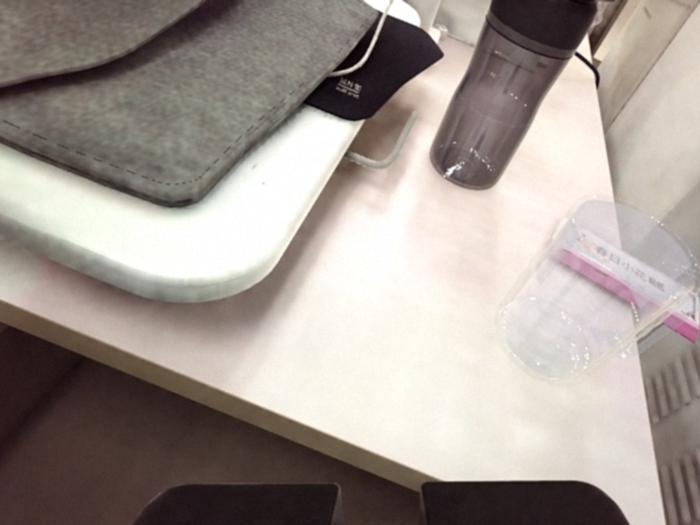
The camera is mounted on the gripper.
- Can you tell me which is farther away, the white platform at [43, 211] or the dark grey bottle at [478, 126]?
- the dark grey bottle
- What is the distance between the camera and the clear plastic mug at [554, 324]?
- 24.8 cm
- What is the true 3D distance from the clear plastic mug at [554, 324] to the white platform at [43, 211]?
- 25.0 cm
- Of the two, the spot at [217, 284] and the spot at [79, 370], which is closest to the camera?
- the spot at [217, 284]
